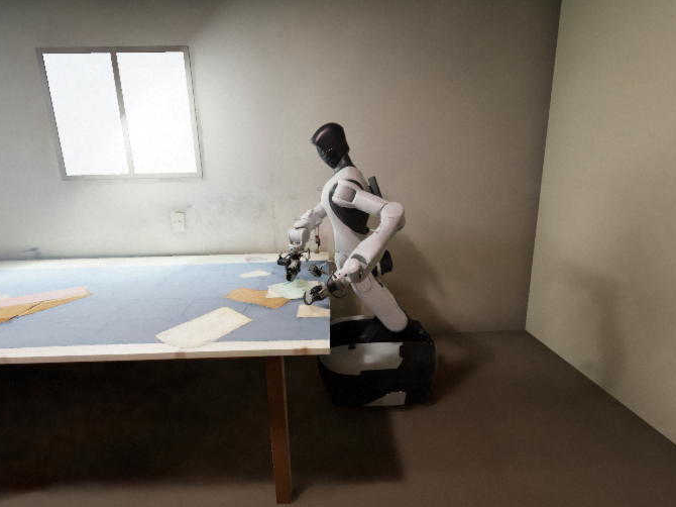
From the viewpoint of this photo, the blue fabric sheet @ (x=160, y=306) is 1.35 meters away.
Between the surface at (x=197, y=283) and the surface at (x=89, y=314), the one closer to the camera is the surface at (x=89, y=314).
distance from the surface at (x=664, y=257) to the blue fabric sheet @ (x=160, y=306) is roughly 2.48 meters
The surface at (x=26, y=305) is at a depth of 1.37 meters.
From the lens, the surface at (x=228, y=305) is about 1.35 meters away.
